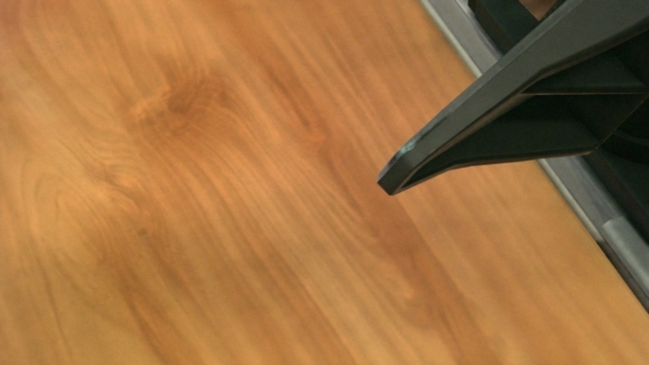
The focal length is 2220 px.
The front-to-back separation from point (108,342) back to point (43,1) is 15.4 centimeters.
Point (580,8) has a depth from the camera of 49.2 centimeters.
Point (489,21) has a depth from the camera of 89.0 centimeters.
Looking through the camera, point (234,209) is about 80.4 centimeters away.
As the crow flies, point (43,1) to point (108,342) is 20.4 centimeters.
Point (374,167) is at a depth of 82.6 centimeters.
